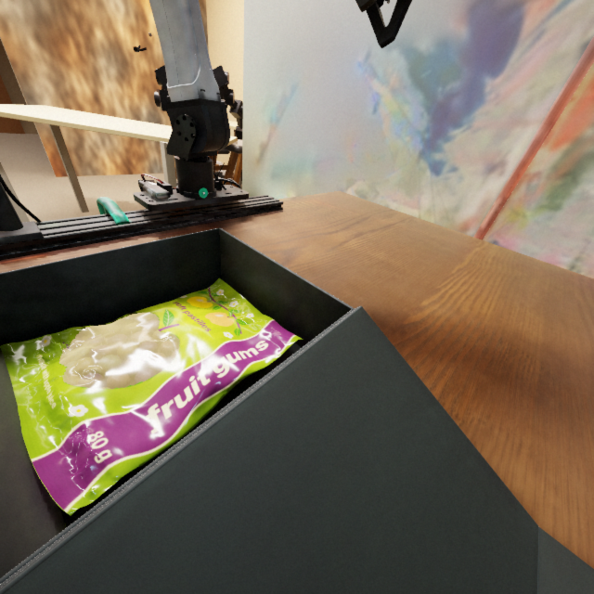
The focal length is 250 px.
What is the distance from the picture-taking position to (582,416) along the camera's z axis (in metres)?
0.238

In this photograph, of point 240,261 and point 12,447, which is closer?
point 12,447

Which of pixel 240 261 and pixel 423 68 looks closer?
pixel 240 261

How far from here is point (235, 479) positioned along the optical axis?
9.9cm

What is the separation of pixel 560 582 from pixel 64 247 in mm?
556

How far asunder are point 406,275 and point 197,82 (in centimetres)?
42.6

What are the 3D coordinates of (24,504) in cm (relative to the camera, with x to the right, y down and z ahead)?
(-11.4, 8.7, 10.3)

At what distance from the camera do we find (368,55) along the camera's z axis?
85.1cm

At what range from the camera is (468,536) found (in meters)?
0.133

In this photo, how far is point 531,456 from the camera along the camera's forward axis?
0.199 m

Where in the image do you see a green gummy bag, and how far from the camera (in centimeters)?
(79,451), 13.6 centimeters

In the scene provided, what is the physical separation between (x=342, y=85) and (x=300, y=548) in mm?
1247

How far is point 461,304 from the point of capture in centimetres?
37.1

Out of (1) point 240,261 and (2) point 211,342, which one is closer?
(2) point 211,342

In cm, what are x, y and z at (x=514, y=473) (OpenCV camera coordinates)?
(16.4, 13.3, 18.6)

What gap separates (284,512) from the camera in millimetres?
101

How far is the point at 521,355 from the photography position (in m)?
0.297

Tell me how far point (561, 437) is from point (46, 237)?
1.970 feet
